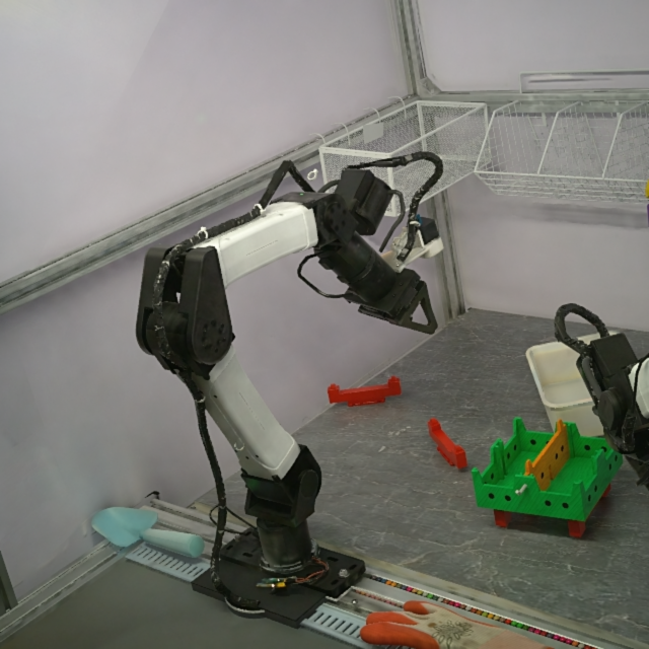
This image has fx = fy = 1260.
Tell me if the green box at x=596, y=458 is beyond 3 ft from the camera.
yes
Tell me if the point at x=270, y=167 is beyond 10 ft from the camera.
no
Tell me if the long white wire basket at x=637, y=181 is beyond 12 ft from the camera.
no
